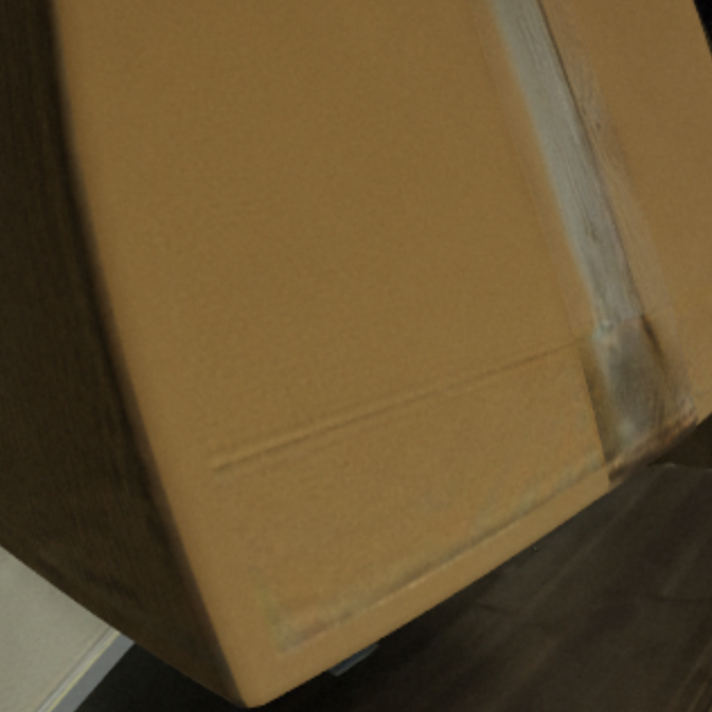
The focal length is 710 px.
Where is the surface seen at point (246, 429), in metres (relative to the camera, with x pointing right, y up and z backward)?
(-0.018, -0.012, -0.112)

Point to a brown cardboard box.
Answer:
[267, 109]

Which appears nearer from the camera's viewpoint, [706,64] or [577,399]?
[577,399]

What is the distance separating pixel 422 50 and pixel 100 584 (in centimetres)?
14.2

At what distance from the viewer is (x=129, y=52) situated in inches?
4.18

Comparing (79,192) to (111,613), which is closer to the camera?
(79,192)

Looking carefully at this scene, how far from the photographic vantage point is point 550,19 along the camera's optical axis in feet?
0.641

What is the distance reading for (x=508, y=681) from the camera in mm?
820

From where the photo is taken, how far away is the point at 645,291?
0.647ft

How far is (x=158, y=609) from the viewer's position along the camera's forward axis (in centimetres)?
12.1

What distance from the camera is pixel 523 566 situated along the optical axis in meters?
1.132

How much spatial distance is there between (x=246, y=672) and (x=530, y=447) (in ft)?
0.265

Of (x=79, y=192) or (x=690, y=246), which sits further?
(x=690, y=246)

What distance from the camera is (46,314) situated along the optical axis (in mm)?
130

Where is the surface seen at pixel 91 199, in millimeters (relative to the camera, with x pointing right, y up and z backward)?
(-41, 24, -102)

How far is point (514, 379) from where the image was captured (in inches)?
6.05

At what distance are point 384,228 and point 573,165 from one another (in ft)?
0.259

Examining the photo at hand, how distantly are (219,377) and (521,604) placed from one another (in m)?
1.011
